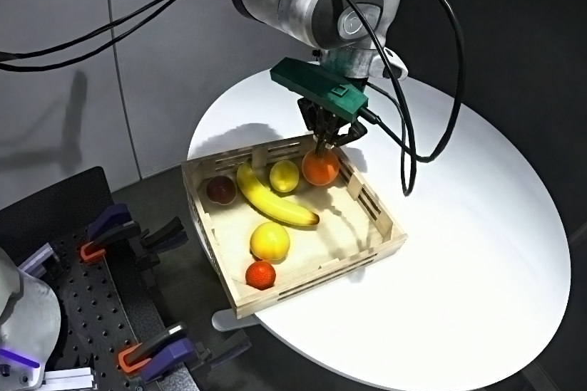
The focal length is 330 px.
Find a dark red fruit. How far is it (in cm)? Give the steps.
Pixel: (218, 191)
Edge pixels: (205, 190), (236, 190)
Size in pixels = 236 - 205 = 31 px
True size ≈ 5.3 cm
Depth = focal length × true size / size in pixels = 330 × 5.3 / 31 = 56.4 cm
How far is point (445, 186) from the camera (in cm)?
71.9
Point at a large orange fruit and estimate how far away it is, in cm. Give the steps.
Pixel: (328, 170)
Edge pixels: (301, 166), (339, 168)
Size in pixels = √((339 - 301)² + (168 - 166)²) = 38 px
True size ≈ 6.9 cm
Depth = focal length × true size / size in pixels = 330 × 6.9 / 38 = 59.9 cm
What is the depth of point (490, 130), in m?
0.956
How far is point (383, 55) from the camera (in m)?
0.250
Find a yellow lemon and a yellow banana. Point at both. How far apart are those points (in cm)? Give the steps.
Yellow lemon: at (289, 171), depth ≈ 56.6 cm
Yellow banana: at (289, 210), depth ≈ 53.5 cm
Gap across the image ≈ 7.0 cm
Depth gap = 56.6 - 53.5 = 3.1 cm
Distance = √(gap across the image² + depth gap²) = √(7.0² + 3.1²) = 7.7 cm
